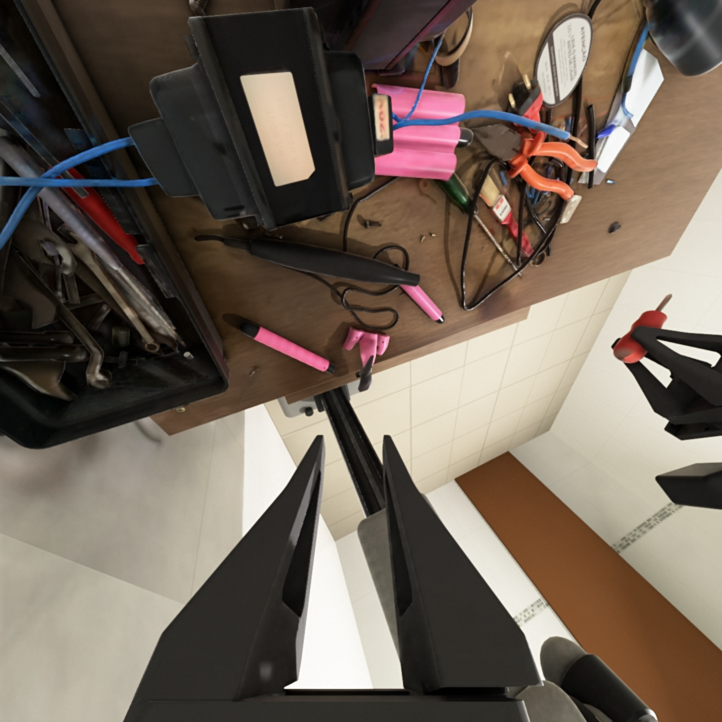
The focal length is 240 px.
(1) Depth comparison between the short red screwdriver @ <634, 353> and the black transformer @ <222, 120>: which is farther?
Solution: short red screwdriver
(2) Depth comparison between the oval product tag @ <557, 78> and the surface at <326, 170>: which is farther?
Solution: oval product tag @ <557, 78>
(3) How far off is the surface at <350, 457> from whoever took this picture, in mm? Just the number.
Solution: 746
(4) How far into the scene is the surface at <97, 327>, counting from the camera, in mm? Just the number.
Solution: 257
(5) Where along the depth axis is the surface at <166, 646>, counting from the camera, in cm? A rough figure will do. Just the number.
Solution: 5
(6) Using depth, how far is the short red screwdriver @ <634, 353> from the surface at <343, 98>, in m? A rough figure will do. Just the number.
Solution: 0.33
